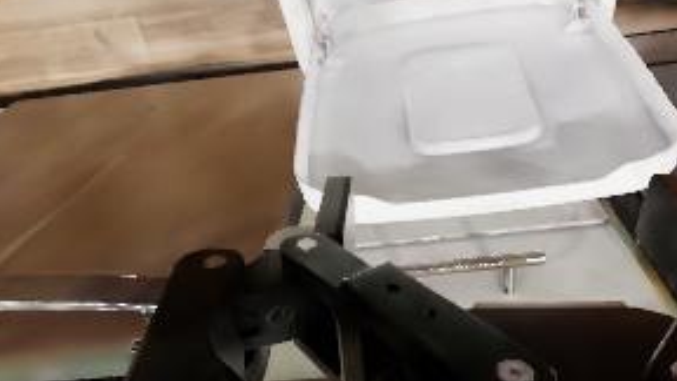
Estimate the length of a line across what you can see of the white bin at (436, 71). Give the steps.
True span ≈ 27.8 cm
Edge pixels: (298, 122), (655, 77)
Apparent span = sqrt((655 - 298)^2 + (122 - 77)^2) = 360 px
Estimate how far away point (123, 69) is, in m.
1.083
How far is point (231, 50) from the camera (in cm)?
106.4
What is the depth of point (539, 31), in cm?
50.5
